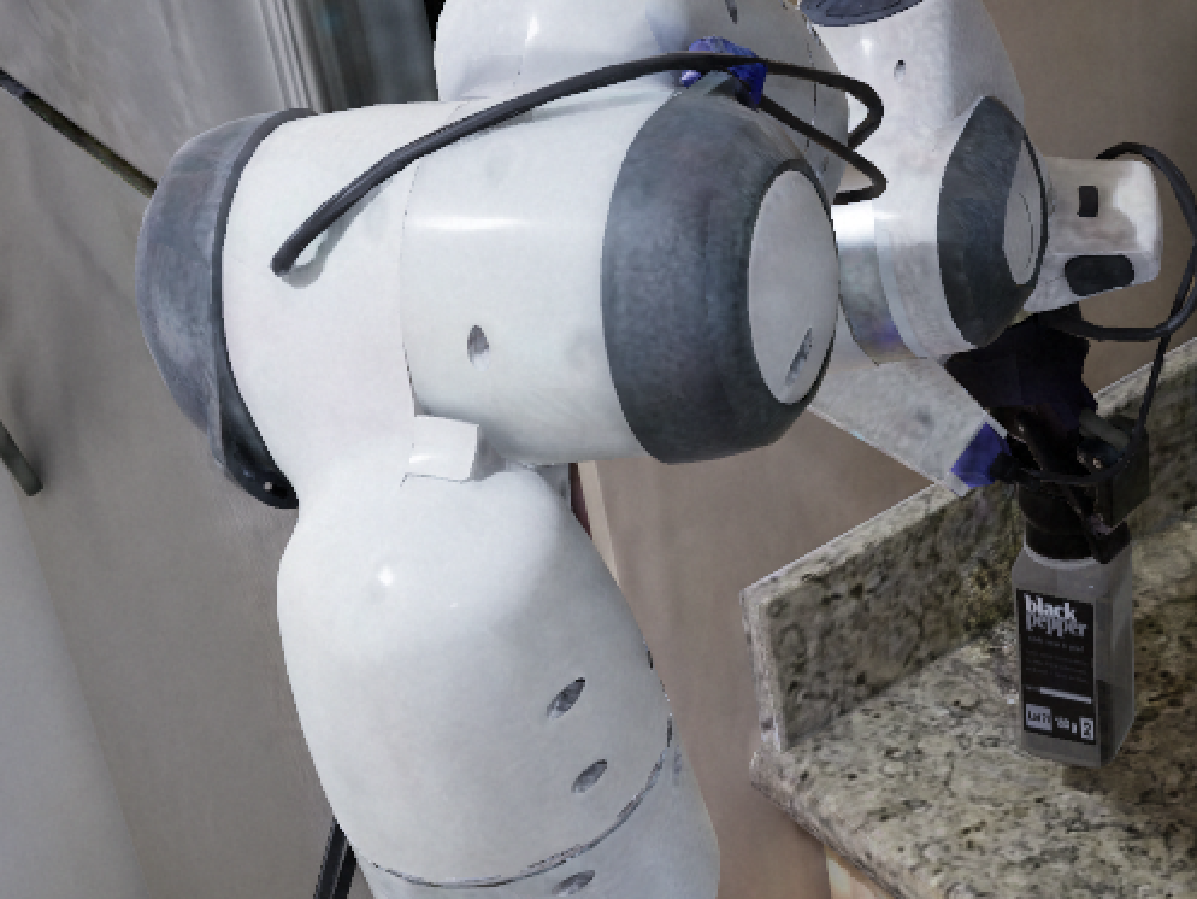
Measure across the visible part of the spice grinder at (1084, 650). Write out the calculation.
True size ≈ 6.5 cm
Endpoints: (1016, 653), (1134, 649)
Size in the image = √((1134 − 1016)² + (653 − 649)²) = 118 px
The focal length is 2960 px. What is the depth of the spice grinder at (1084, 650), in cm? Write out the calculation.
Depth = focal length × true size ÷ size in the image = 2960 × 6.5 ÷ 118 = 163.1 cm
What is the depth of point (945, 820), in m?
1.608
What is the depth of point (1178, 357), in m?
1.749
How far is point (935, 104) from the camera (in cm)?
124.1
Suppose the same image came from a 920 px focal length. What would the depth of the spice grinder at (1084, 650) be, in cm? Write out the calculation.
Depth = focal length × true size ÷ size in the image = 920 × 6.5 ÷ 118 = 50.7 cm
